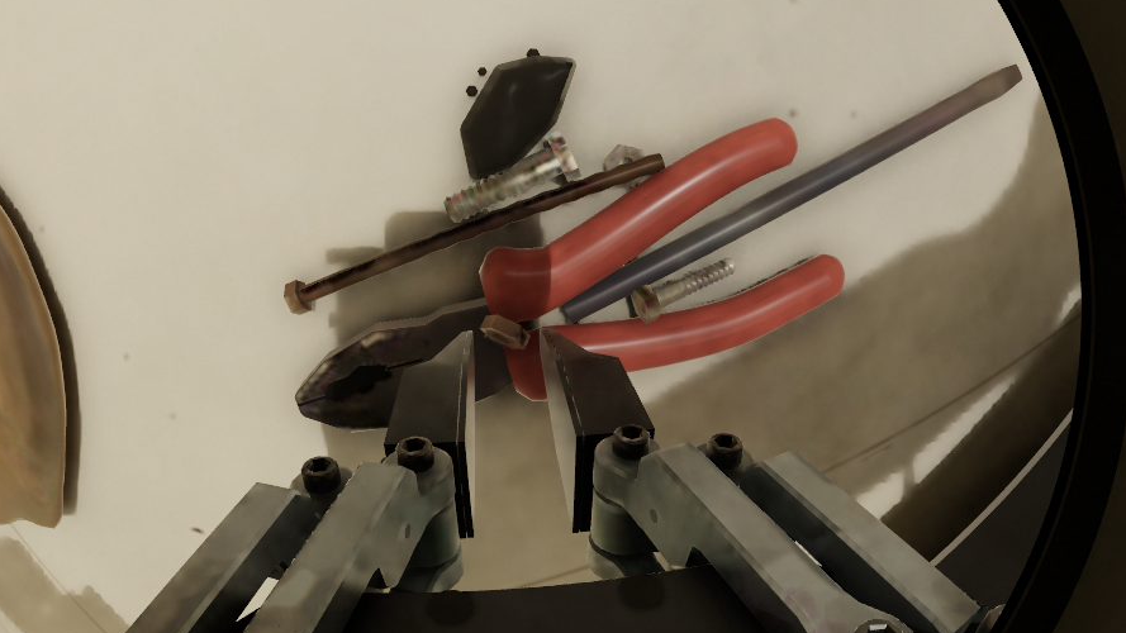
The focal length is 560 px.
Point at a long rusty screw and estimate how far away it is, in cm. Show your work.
Position in the image: (576, 190)
Edges: (286, 301), (664, 166)
Size in pixels = sqrt((664 - 286)^2 + (301 - 166)^2) = 401 px
Real size ≈ 11.3 cm
Distance = focal length * real size / size in pixels = 560 * 11.3 / 401 = 15.8 cm
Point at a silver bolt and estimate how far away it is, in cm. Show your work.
Position in the image: (554, 157)
Edges: (446, 211), (571, 152)
Size in pixels = sqrt((571 - 446)^2 + (211 - 152)^2) = 138 px
Real size ≈ 3.7 cm
Distance = focal length * real size / size in pixels = 560 * 3.7 / 138 = 15.0 cm
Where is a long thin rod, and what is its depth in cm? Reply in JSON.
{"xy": [879, 150], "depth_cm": 13.8}
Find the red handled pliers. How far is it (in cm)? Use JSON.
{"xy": [367, 391], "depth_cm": 16.5}
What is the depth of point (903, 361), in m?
0.17
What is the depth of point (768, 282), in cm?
15.6
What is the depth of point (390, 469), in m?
0.06
